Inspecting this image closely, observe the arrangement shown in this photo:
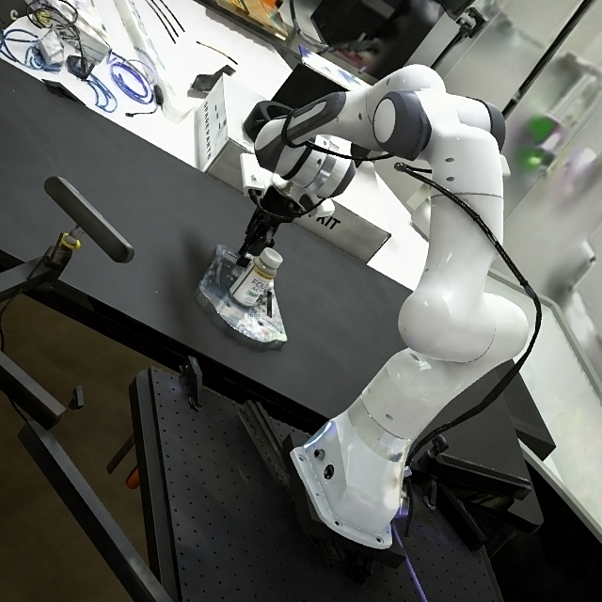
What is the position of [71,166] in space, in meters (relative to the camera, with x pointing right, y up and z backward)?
(-0.422, 0.249, -3.033)

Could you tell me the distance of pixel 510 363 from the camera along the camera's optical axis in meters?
4.329

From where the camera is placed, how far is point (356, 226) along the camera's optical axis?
3.492 metres

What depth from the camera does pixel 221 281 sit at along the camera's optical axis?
2.995 m

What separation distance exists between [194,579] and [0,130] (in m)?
1.057

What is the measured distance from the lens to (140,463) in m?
2.462

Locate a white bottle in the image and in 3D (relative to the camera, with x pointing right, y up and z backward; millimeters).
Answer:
(244,292), at (-102, 16, -2957)

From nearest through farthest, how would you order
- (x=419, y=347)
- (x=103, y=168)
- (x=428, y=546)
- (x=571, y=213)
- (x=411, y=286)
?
(x=419, y=347)
(x=428, y=546)
(x=103, y=168)
(x=411, y=286)
(x=571, y=213)

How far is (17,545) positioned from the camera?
130.90 inches

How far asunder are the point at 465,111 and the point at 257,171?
0.575 meters

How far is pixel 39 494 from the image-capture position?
11.471 feet

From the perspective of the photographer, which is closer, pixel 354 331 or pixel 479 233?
pixel 479 233

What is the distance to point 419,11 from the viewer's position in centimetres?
442.4

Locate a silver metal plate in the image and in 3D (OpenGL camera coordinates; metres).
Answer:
(263,314), at (-0.068, -0.025, -2.998)

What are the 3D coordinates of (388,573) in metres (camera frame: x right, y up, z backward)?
(0.139, -0.429, -2.594)

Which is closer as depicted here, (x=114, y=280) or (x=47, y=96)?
(x=114, y=280)

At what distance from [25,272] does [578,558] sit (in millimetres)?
1781

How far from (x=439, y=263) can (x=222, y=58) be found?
172.3 cm

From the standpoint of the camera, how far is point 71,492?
221.3cm
